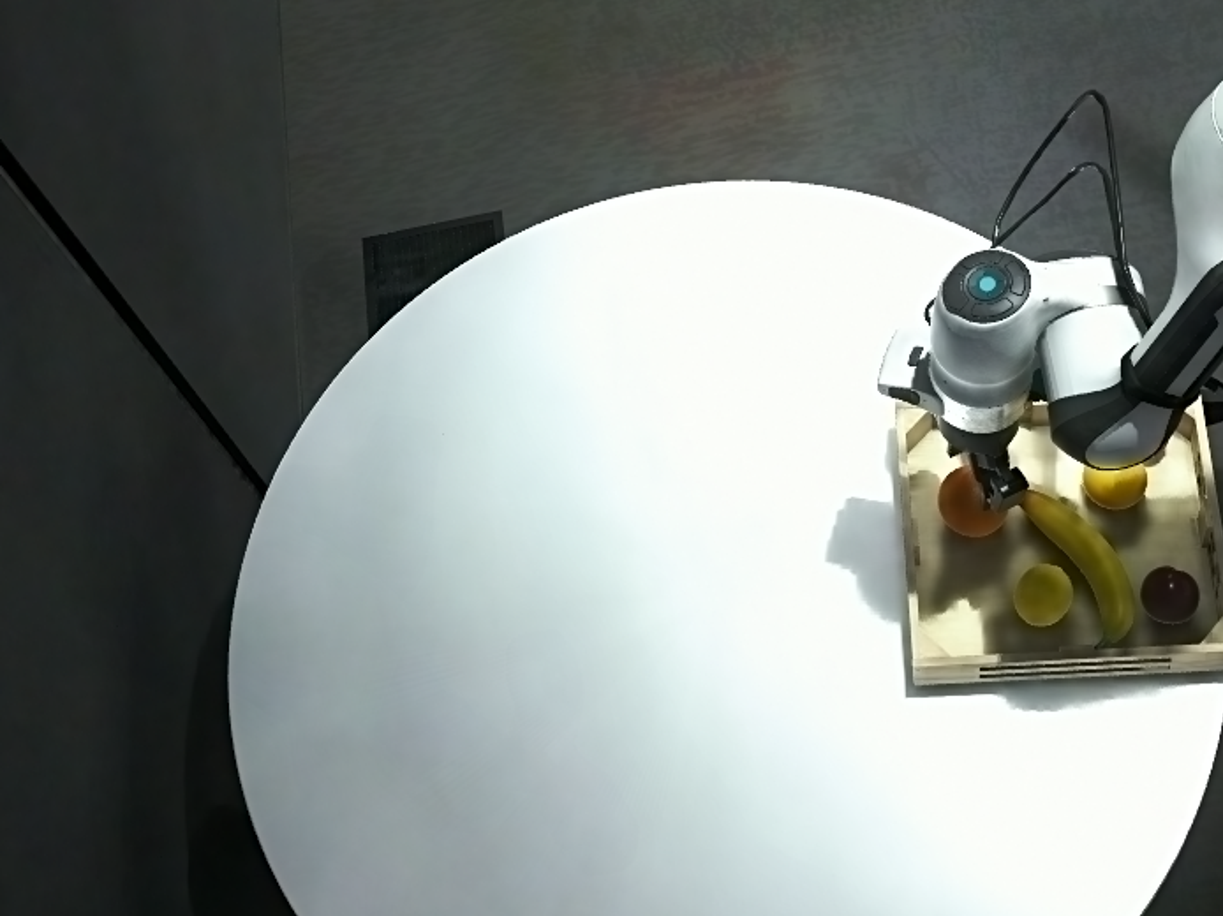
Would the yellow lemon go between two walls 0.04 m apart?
No

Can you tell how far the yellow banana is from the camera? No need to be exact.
1.8 m

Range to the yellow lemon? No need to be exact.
1.7 m

